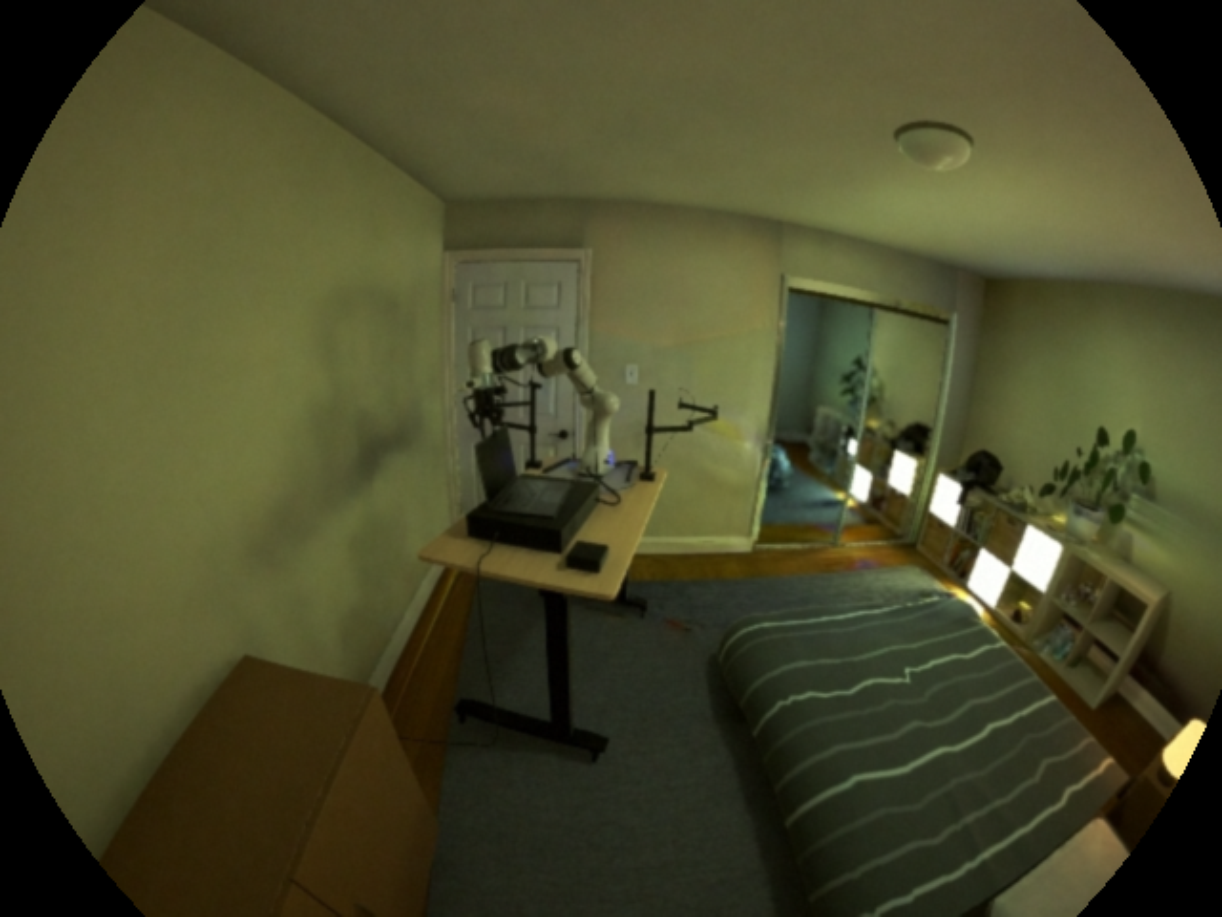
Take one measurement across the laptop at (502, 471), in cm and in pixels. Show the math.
Actual size ≈ 36.6 cm
Opposite edges: (473, 445), (554, 519)
Apparent size = √((554 − 473)² + (519 − 445)²) = 110 px
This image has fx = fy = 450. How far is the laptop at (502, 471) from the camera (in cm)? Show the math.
Distance from the camera = focal length × actual size / apparent size = 450 × 36.6 / 110 = 149.7 cm
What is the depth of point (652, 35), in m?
0.785
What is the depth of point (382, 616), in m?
1.903
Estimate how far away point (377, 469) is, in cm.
190.5
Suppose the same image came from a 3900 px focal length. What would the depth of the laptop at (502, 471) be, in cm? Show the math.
Distance from the camera = focal length × actual size / apparent size = 3900 × 36.6 / 110 = 1297.6 cm
